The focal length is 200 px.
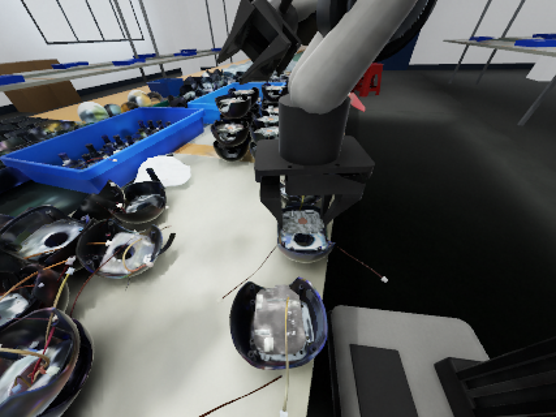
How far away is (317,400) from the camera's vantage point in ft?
2.325

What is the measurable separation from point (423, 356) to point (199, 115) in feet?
3.328

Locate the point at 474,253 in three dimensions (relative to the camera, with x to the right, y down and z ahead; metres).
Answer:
(1.100, 0.255, 1.198)

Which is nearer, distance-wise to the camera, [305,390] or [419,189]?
[305,390]

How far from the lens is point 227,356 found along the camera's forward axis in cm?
18.5

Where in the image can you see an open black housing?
(150,196)

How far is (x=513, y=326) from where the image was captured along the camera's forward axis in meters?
0.915

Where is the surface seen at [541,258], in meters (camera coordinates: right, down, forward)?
(1.419, 0.274, 1.179)

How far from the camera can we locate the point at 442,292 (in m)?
1.020

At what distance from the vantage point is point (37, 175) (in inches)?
14.97

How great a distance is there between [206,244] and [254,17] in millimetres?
325

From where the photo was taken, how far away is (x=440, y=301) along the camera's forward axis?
0.986 metres

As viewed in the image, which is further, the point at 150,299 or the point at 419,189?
the point at 419,189

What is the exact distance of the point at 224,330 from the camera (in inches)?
7.93

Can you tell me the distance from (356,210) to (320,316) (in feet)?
4.555

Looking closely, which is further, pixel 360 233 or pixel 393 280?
pixel 360 233

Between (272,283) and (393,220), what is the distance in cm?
138.6

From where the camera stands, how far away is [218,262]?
26.2 cm
